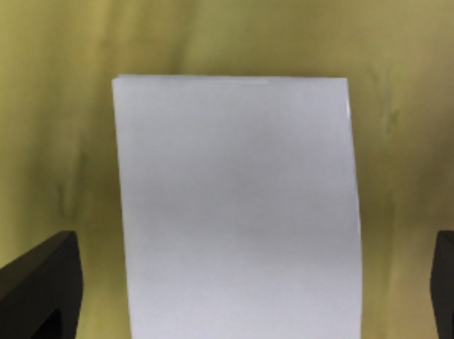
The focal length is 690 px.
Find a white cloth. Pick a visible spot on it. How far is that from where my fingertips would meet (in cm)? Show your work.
Where the fingertips would meet: pixel (256, 257), depth ≈ 13.2 cm
White cloth: pixel (245, 154), depth ≈ 14.4 cm
Forward = object depth - fingertip depth = 14.4 - 13.2 = 1.2 cm
Right of the fingertips ≈ -0.2 cm
Down from the fingertips ≈ -1.9 cm
Total distance = √(forward² + right² + down²) = √(1.2² + (-0.2)² + (-1.9)²) = 2.3 cm
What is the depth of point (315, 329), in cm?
16.9
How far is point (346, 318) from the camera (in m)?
0.168
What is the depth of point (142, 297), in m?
0.162
